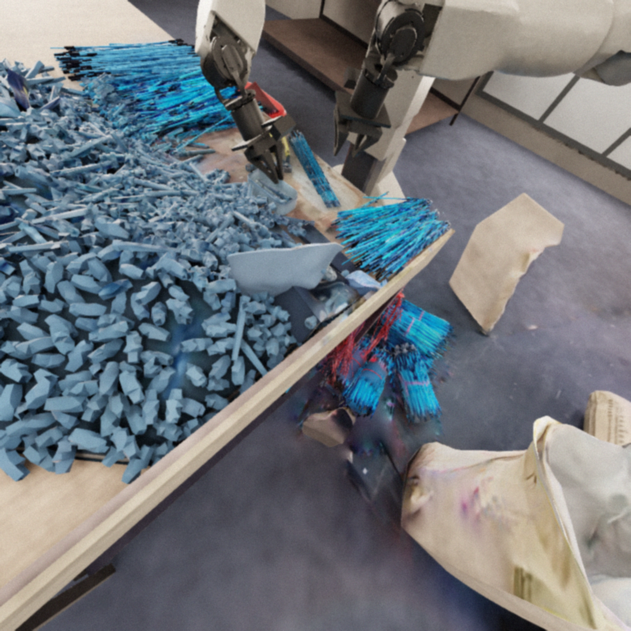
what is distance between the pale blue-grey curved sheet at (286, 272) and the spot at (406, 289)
Somewhere around 1.382 m.
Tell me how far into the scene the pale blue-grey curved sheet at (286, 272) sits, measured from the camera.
That's 0.439 m.
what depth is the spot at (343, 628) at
Close to 0.920 m.
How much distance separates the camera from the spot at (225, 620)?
Maybe 0.872 m.
